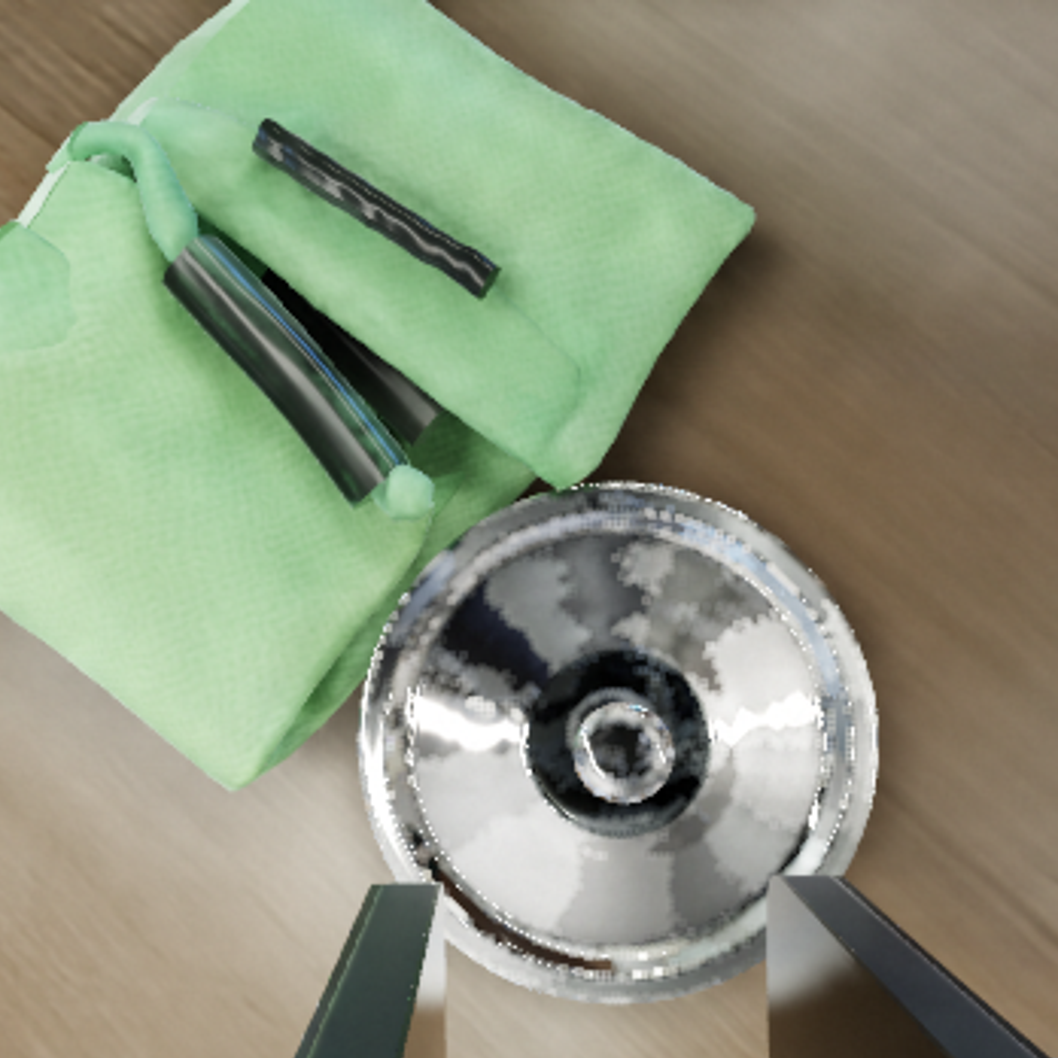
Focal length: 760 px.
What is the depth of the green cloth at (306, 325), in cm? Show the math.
Actual size ≈ 13.1 cm
Edges: (54, 647), (512, 64)
Size in the image = √((512 − 54)² + (647 − 64)²) = 741 px
Distance from the camera = focal length × actual size / size in the image = 760 × 13.1 / 741 = 13.4 cm
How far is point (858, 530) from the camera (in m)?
0.150
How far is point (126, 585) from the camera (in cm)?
12.6
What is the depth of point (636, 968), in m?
0.143
